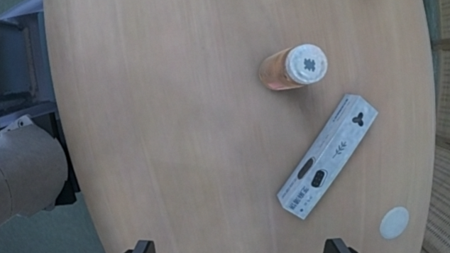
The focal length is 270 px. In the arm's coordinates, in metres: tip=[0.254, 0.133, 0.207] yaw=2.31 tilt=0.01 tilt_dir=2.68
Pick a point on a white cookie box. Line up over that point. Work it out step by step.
White cookie box: pixel (311, 168)
Where the gripper would land: (227, 137)
Offset right in the image ≈ 0.125 m
Offset up in the image ≈ -0.037 m
Image right, in the arm's axes = (cos(yaw), sin(yaw)) = (cos(2.31), sin(2.31)) = (-0.674, 0.739)
Image up, in the arm's axes = (-sin(yaw), cos(yaw)) = (-0.739, -0.674)
Move = offset right × image right + offset up × image up = 0.125 × (-0.674, 0.739) + (-0.037) × (-0.739, -0.674) = (-0.057, 0.117) m
New position = tip + move = (0.254, 0.133) + (-0.057, 0.117) = (0.197, 0.250) m
Length of the move = √((-0.057)² + 0.117²) = 0.130 m
Lined up before the move (within 0.02 m)? 0.130 ≥ 0.02, so no
